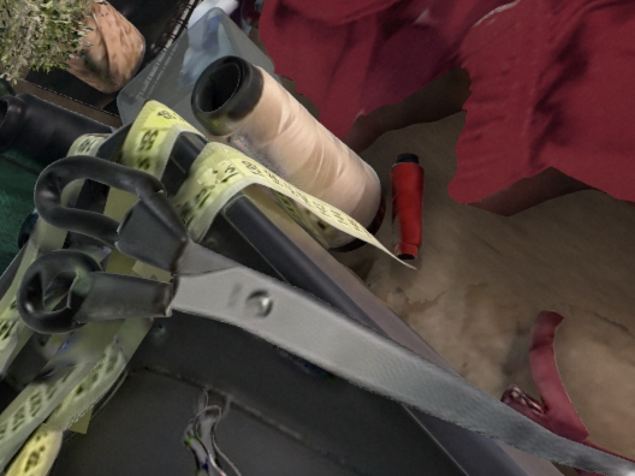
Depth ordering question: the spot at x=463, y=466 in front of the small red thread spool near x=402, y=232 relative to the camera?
Yes.
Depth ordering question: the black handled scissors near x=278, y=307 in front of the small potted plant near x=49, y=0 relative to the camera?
Yes.
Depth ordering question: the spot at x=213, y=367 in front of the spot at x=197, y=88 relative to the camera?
Yes.
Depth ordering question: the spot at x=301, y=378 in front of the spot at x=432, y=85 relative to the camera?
Yes.
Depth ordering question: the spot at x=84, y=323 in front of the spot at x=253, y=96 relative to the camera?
Yes.
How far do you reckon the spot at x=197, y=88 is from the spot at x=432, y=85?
4.2 in.
